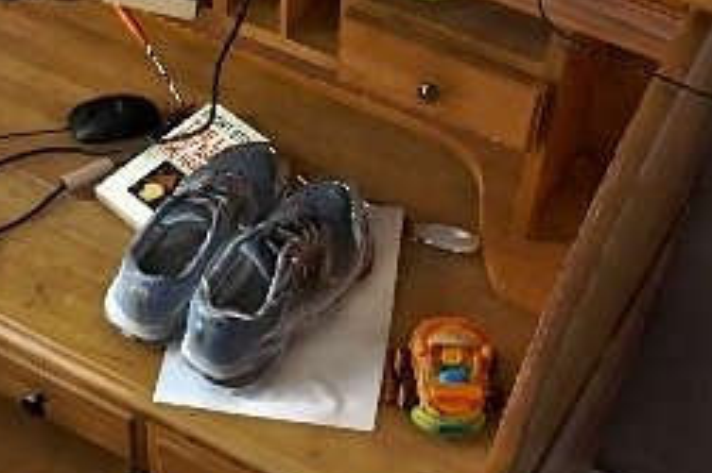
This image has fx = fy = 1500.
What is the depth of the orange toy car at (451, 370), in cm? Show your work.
Physical size ≈ 11.6 cm
Edges: (451, 317), (451, 435)
Size in pixels = 435 − 317 = 118 px
Depth = focal length × physical size ÷ size in pixels = 1500 × 11.6 ÷ 118 = 147.5 cm
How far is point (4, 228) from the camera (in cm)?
158.0
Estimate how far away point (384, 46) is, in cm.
142.8
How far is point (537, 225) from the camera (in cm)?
155.5
